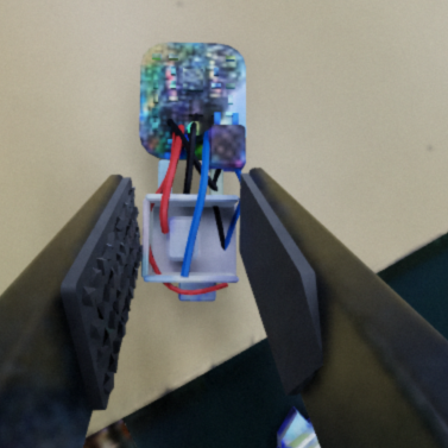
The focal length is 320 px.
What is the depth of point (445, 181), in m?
0.16
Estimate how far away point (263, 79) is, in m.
0.16
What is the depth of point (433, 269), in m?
0.16
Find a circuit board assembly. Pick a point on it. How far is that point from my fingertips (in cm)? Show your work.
Where the fingertips would meet: at (188, 215), depth ~ 9.1 cm
Circuit board assembly: at (194, 257), depth ~ 9.8 cm
Forward = object depth - fingertip depth = 9.8 - 9.1 = 0.7 cm
Right of the fingertips ~ 0.1 cm
Down from the fingertips ~ 1.3 cm
Total distance = sqrt(forward**2 + right**2 + down**2) = sqrt(0.7**2 + 0.1**2 + 1.3**2) = 1.5 cm
